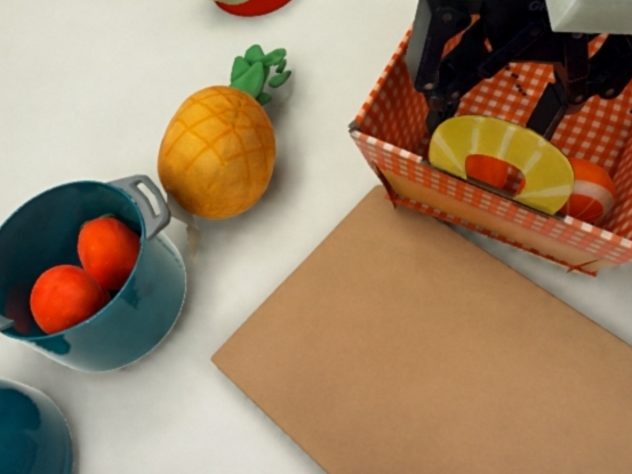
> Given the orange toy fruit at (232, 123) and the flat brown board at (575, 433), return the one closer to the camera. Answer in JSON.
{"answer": "flat brown board"}
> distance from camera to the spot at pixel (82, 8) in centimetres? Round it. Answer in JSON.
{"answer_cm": 72}
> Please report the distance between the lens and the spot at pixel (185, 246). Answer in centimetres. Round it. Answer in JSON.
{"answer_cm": 55}
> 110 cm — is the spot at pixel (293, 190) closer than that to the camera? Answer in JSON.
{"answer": true}
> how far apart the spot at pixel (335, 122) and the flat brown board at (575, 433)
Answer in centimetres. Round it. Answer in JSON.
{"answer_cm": 29}
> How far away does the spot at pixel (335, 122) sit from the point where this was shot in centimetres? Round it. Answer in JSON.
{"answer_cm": 58}
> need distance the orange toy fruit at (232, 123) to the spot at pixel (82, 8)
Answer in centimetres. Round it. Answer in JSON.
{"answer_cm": 32}
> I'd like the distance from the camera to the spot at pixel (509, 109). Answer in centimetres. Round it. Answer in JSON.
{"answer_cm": 53}
